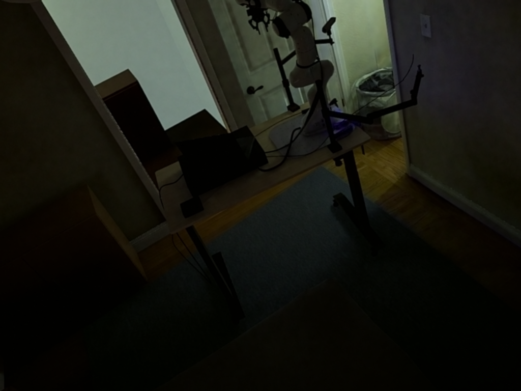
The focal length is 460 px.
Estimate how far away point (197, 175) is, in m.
2.611
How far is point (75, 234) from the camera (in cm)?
310.1
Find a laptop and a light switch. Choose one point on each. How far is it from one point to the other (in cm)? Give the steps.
Laptop: at (232, 147), depth: about 246.8 cm
Light switch: at (428, 30), depth: about 256.2 cm
Difference across the image: about 128.3 cm
Depth difference = 256.2 - 246.8 = 9.4 cm
Distance = sqrt(difference across the image^2 + depth difference^2) = sqrt(128.3^2 + 9.4^2) = 128.6 cm
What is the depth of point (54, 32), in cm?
287.7
